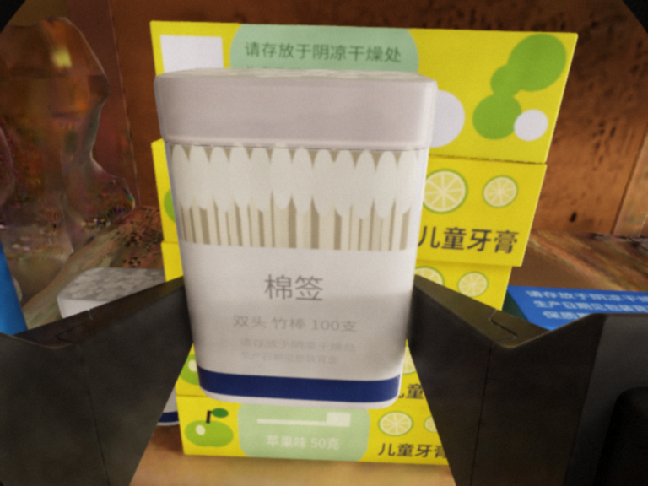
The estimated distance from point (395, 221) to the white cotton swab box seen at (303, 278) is 0.024 m.
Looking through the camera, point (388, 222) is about 0.089 m away.
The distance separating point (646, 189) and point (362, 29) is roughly 0.529 m.
